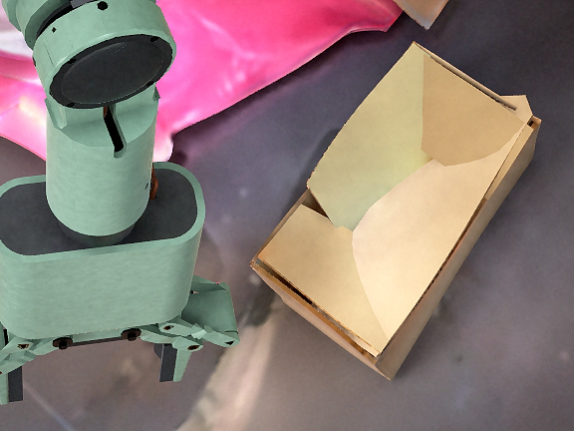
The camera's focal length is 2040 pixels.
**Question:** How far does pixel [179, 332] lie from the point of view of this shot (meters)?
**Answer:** 1.04 m

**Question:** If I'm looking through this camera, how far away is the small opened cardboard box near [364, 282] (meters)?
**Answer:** 1.18 m

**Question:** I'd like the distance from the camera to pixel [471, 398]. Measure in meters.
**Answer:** 1.28 m

